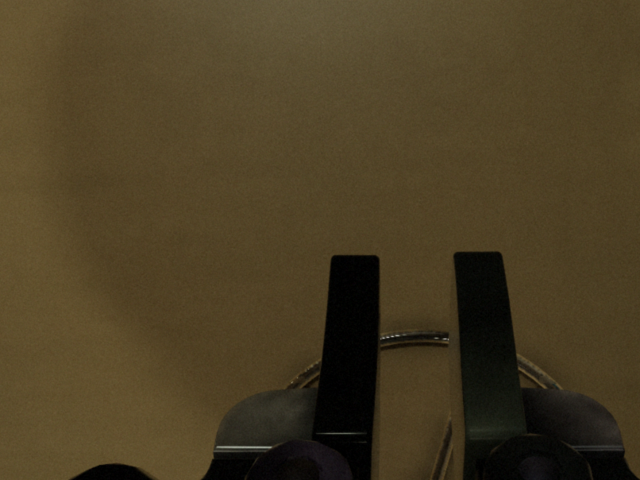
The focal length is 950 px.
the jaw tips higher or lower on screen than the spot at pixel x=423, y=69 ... Lower
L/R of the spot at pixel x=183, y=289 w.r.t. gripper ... Left
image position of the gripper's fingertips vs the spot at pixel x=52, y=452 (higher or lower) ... Higher
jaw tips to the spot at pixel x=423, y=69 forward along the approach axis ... 0.242 metres
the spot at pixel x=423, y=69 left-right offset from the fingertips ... Right: 0.010 metres
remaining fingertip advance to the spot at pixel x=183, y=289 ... 0.188 metres
